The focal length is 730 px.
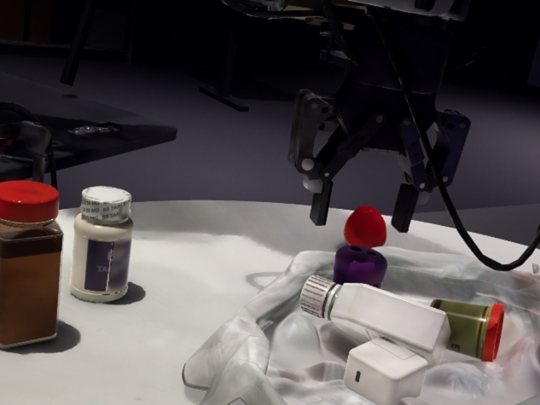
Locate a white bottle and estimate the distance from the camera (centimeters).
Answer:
(352, 308), 54.4 centimeters

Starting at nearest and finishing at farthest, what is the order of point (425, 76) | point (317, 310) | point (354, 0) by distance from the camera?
1. point (354, 0)
2. point (425, 76)
3. point (317, 310)

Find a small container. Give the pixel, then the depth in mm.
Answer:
(107,249), 566 mm

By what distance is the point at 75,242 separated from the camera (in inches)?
22.56

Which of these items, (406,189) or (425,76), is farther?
(406,189)

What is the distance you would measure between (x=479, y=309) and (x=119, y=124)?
55.4cm

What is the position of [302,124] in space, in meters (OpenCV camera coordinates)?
(0.024, -0.059, 0.544)

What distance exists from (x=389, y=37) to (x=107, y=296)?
294mm

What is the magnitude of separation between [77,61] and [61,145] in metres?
0.265

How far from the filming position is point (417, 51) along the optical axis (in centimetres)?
52.0

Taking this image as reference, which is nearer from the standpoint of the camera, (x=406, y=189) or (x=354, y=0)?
(x=354, y=0)

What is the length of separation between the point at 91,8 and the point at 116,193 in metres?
0.581

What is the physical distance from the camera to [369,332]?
546 mm

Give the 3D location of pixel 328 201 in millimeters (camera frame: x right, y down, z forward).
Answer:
(47, -1, 574)

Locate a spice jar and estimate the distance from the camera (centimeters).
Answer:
[28, 294], 49.3 centimeters

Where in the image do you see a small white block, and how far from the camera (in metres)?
(400, 374), 0.486 metres

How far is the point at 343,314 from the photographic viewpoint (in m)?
0.547

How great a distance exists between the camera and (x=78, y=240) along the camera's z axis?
1.868 feet

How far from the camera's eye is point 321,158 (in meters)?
0.581

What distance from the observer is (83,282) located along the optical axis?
575 millimetres

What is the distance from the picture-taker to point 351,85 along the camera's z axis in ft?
1.793
